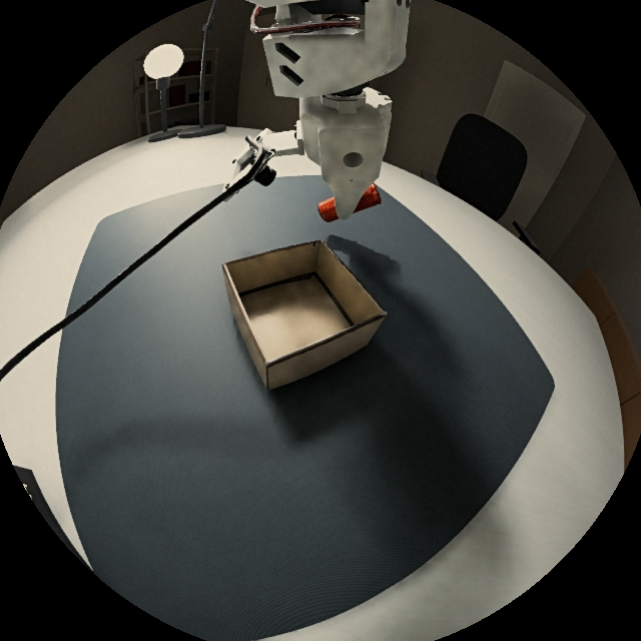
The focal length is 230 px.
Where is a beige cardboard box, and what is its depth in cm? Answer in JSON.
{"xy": [276, 301], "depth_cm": 14.1}
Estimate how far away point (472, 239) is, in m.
0.282
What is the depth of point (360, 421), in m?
0.113
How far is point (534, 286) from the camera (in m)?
0.257
